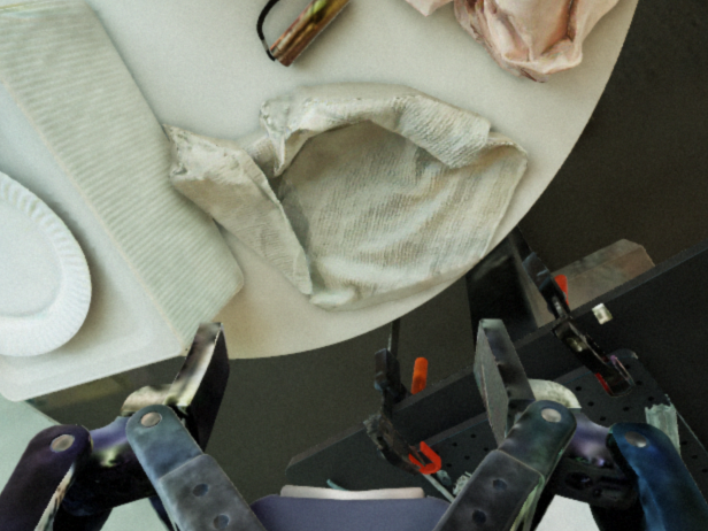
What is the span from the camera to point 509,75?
1.627 ft

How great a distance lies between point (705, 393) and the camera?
51.1 cm

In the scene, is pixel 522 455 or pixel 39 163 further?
pixel 39 163

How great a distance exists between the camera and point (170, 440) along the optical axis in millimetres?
115

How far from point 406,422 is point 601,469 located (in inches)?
19.16

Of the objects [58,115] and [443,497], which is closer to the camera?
[58,115]

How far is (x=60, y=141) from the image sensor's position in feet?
1.43

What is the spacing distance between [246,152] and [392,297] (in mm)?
252

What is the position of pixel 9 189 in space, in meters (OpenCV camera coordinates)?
(-0.307, -0.068, 0.437)

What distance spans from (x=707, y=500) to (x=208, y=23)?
0.75 metres

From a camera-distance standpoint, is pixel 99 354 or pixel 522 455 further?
pixel 99 354

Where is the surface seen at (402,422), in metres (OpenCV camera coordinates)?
(0.058, 0.187, 0.583)

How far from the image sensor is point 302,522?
0.10m

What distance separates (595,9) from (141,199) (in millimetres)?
461

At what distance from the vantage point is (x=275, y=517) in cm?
10.1

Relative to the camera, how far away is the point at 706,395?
1.680ft

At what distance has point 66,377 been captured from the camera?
0.56 metres
